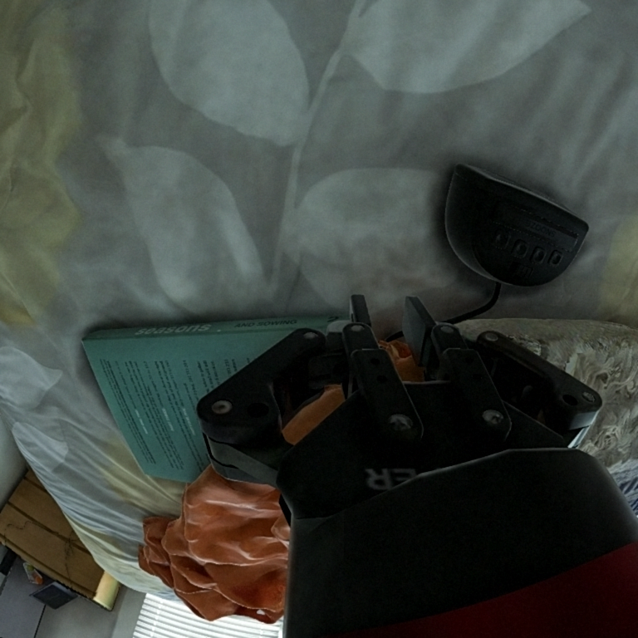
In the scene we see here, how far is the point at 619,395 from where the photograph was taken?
0.474 ft

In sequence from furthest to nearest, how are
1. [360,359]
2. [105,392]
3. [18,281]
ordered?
[105,392] > [18,281] > [360,359]

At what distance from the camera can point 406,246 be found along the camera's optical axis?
0.624 ft

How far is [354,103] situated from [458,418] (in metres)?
0.165

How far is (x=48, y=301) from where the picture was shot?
20.2 cm

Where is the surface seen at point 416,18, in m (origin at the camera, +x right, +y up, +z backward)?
(0.058, 0.178, -0.128)

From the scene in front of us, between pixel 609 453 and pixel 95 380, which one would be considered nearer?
pixel 609 453

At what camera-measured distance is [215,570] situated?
1.088ft

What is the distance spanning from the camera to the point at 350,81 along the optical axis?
0.482ft

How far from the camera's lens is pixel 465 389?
0.276 ft

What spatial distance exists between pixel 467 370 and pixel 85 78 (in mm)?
267

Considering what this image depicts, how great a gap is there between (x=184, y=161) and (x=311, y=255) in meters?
0.098

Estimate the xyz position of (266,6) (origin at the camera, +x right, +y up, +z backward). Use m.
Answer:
(-0.030, 0.176, -0.121)

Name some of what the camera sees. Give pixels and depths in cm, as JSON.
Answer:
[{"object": "black electronic gadget", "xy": [504, 236], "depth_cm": 16.2}]

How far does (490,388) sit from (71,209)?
28.2 cm

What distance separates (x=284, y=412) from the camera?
109 millimetres

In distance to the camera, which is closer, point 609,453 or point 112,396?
point 609,453

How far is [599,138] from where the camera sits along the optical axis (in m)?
0.152
